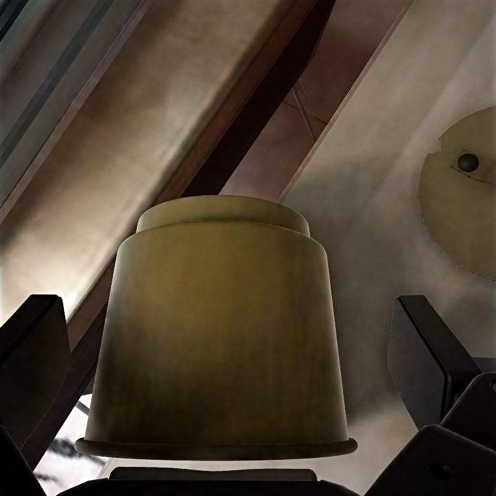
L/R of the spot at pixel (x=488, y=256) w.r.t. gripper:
right
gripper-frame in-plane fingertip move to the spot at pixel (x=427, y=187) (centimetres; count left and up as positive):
-6.2, 2.7
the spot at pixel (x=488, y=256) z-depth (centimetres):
15.3
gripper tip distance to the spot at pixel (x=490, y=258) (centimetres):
8.0
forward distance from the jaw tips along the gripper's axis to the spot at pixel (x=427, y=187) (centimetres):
2.7
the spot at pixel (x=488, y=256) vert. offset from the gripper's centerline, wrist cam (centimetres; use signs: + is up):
1.0
